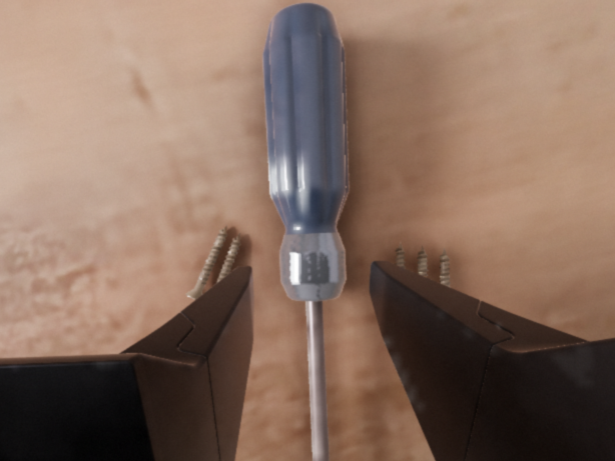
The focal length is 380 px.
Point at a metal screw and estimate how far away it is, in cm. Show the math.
Pixel: (206, 267)
Edge pixels: (192, 297), (226, 233)
Apparent span = √((226 - 192)² + (297 - 233)²) = 72 px
Real span ≈ 2.7 cm
Distance from the camera = focal length · real span / apparent span = 380 · 2.7 / 72 = 14.2 cm
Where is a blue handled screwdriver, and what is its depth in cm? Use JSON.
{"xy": [322, 176], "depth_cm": 11.8}
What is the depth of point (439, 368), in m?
0.07
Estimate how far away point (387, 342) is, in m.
0.10
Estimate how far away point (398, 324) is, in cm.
8.9
